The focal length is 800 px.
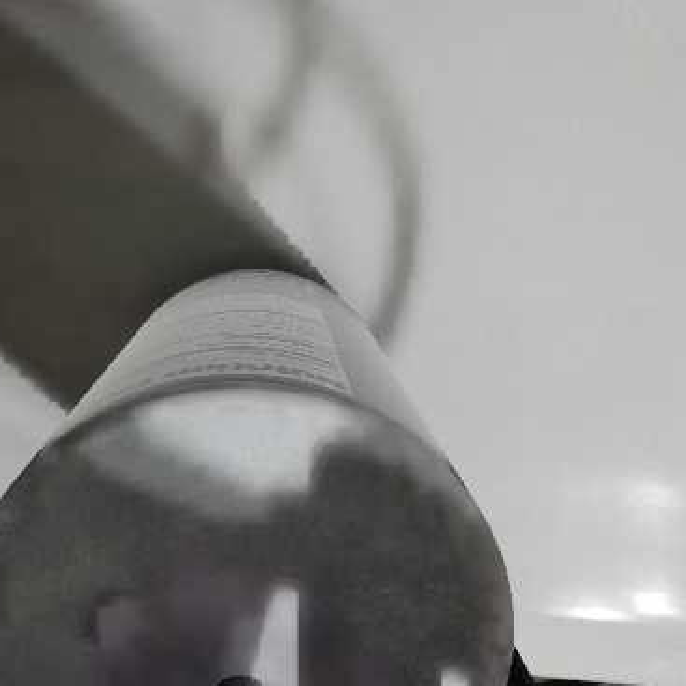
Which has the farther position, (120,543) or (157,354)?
(157,354)

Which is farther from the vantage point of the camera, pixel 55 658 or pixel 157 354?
pixel 157 354

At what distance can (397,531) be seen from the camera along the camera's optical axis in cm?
11.8

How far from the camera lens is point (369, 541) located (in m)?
0.12

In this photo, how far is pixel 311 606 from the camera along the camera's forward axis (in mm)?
119

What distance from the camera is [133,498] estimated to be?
0.372ft

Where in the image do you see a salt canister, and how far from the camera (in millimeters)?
(126, 658), 119 millimeters

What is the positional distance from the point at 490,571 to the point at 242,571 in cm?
3.7

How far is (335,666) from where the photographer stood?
0.12m

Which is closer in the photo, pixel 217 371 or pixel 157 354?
pixel 217 371

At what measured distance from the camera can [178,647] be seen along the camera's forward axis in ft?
0.39

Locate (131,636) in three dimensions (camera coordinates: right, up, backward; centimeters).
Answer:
(-3.2, -4.5, -11.8)

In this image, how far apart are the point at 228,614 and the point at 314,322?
0.236 feet

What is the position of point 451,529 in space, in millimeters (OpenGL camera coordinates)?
(16, -28, -118)

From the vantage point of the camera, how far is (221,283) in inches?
8.64

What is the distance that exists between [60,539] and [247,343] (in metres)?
0.05

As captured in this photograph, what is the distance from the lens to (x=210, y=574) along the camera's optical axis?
0.12 m

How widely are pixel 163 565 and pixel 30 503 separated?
0.070 ft
